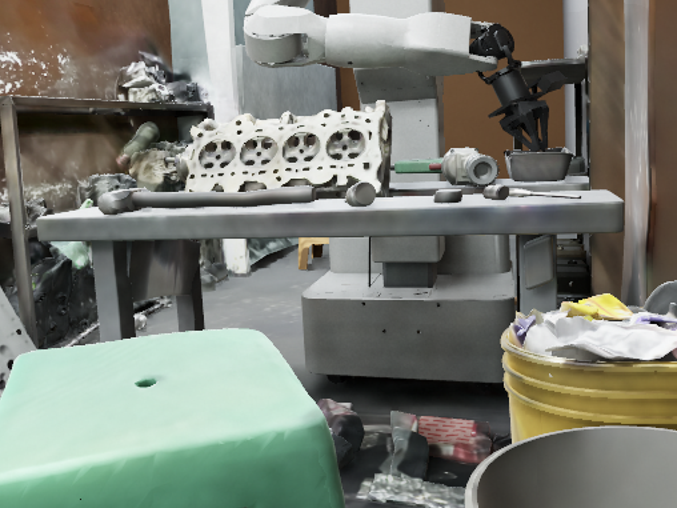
additional distance the spot at (x=37, y=12) beyond the green plastic stool at (x=255, y=432) (cm) ... 158
the sledgehammer at (x=132, y=198) distance from the foil wrapper at (x=412, y=492) (cm) ... 68
sensor-to-foil wrapper at (x=412, y=492) distance (cm) ... 114
lens-to-sledgehammer at (x=132, y=198) distance (cm) ... 108
camera depth of the spot at (x=643, y=290) (cm) ... 95
depth at the spot at (x=125, y=448) (cm) ... 49
the spot at (x=388, y=271) depth (cm) ... 165
estimated depth of the spot at (x=148, y=115) (cm) ... 271
